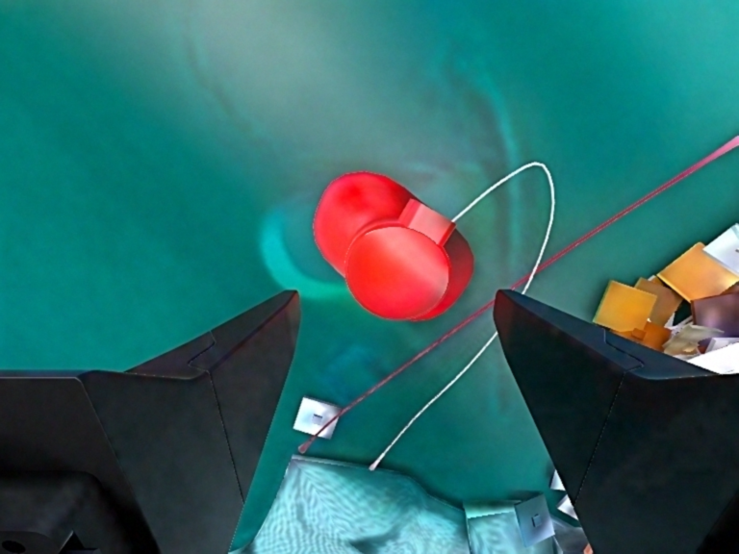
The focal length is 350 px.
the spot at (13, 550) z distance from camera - 4 centimeters
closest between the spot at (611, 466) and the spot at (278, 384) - The spot at (611, 466)
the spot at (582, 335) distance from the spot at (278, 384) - 7 centimeters
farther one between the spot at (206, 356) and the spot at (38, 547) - The spot at (206, 356)
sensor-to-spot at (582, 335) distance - 7 centimeters
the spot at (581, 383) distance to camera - 7 centimeters
